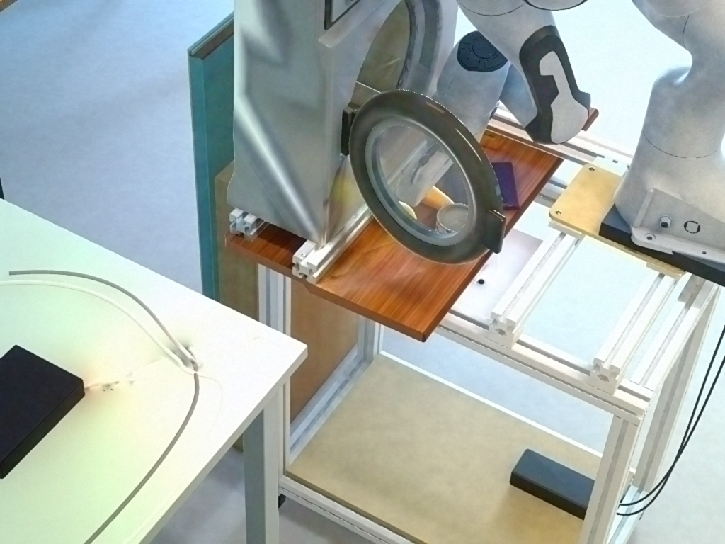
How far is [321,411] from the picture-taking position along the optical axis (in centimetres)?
252.9

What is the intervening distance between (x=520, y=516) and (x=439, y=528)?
149mm

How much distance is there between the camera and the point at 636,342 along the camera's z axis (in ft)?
5.867

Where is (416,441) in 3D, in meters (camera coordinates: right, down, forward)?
(0.101, 0.317, 2.458)

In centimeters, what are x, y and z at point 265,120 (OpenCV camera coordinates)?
(-13.2, -20.6, 178.5)

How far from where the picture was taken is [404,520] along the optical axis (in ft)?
7.654

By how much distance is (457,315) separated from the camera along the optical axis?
1.900 m

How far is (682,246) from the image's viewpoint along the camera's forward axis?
1.856 m

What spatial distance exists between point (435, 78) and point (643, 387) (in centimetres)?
56.7

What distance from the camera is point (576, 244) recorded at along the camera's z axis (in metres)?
1.954

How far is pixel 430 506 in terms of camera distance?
2.356m

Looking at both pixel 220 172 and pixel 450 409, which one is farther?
pixel 450 409

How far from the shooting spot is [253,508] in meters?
2.117

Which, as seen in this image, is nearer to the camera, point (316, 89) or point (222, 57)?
point (316, 89)

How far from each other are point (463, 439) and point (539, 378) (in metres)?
0.639

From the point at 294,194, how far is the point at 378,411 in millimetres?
767

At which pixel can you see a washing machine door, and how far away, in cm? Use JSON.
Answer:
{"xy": [437, 195], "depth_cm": 172.7}

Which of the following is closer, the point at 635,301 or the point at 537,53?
the point at 537,53
